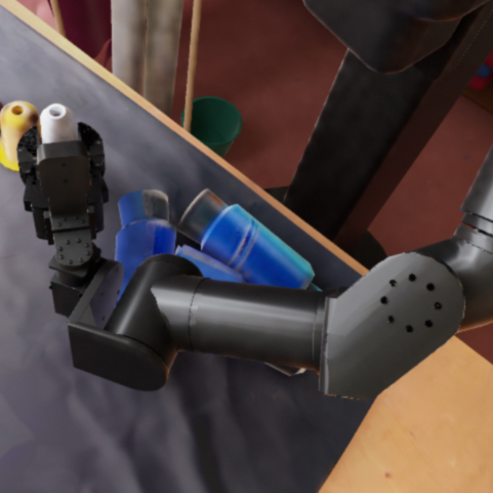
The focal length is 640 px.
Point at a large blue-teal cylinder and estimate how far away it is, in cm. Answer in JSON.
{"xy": [213, 217], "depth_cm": 83.4}
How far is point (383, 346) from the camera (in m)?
0.491
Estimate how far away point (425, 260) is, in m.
0.483
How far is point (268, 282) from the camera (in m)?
0.817
